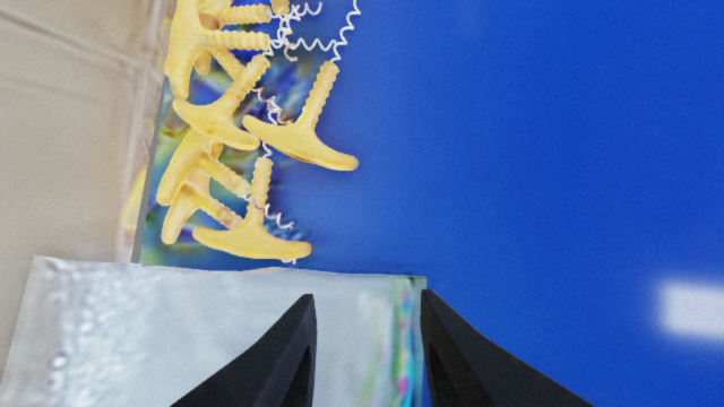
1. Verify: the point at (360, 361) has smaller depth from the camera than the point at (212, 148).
yes
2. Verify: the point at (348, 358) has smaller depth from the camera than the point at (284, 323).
no
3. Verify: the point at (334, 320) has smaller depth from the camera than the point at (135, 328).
yes
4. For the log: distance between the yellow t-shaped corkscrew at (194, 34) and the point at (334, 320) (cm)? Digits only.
19.8
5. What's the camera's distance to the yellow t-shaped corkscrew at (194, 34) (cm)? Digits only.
23.9
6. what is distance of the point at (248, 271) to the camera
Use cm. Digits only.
24.7
